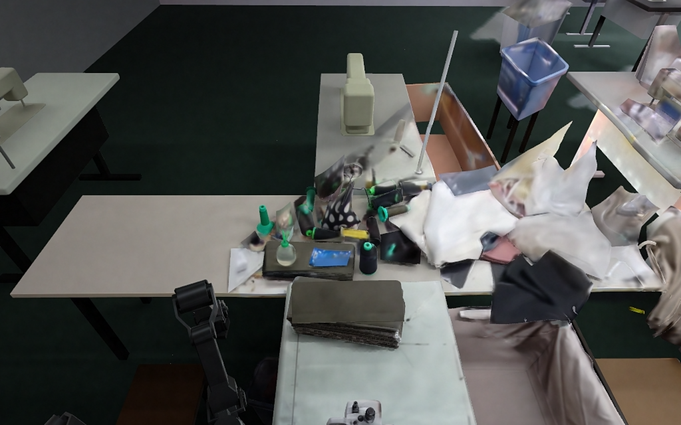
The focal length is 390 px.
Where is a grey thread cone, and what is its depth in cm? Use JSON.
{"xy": [416, 186], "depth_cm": 166.4}
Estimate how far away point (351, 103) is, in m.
1.815
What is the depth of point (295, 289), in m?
1.161
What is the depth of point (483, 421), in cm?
128.4
